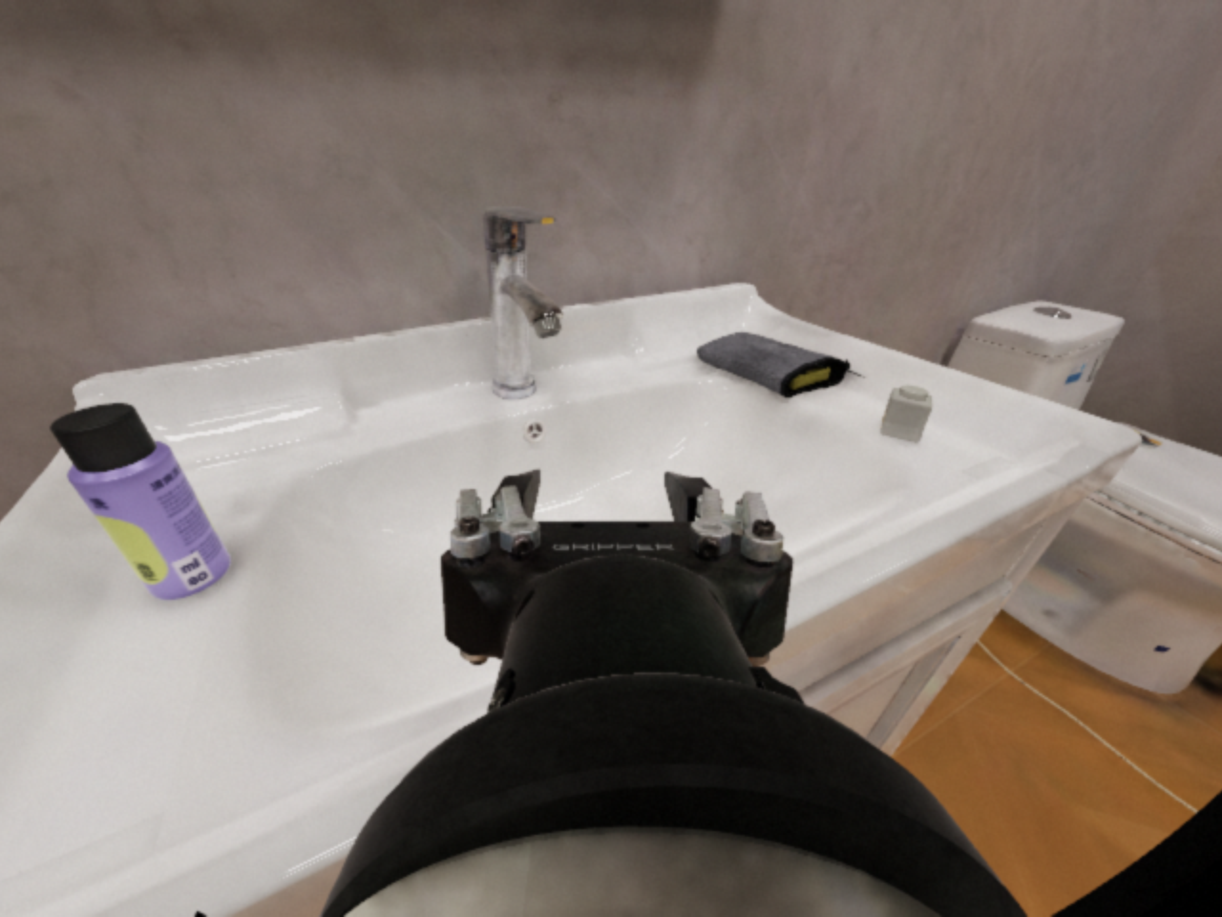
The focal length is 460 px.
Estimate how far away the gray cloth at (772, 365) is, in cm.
54.8
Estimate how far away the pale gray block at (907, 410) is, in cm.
41.9
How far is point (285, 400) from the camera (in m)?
0.475
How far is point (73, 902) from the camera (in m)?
0.162
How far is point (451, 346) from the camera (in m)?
0.537
